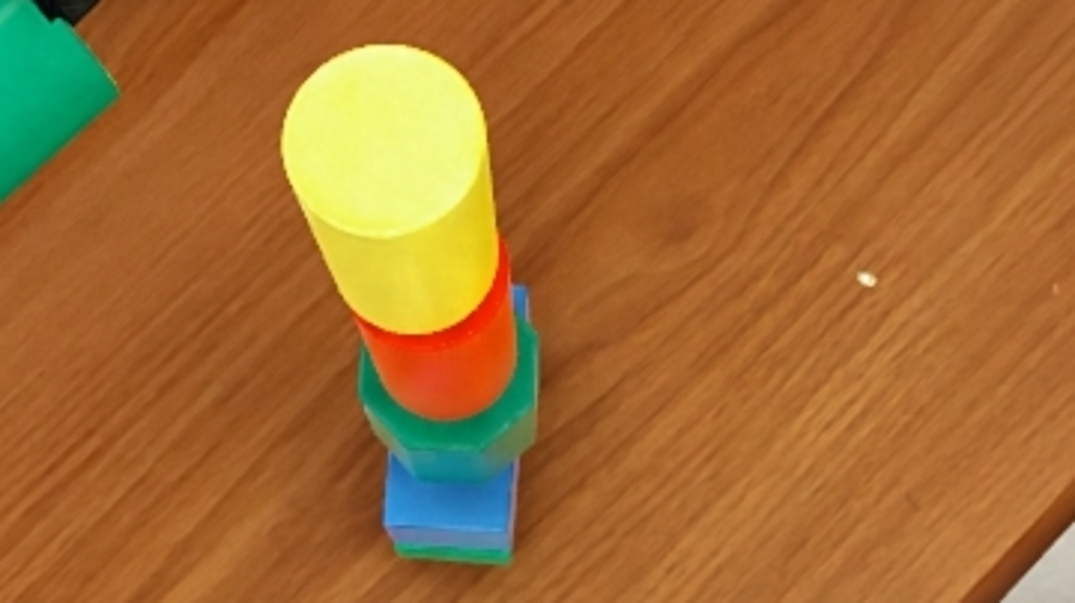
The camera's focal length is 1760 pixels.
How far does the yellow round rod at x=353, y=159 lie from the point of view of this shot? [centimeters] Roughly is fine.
26

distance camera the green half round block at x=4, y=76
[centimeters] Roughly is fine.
22

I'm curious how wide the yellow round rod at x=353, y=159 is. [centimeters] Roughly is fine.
3

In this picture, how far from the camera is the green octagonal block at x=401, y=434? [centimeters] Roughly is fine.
37

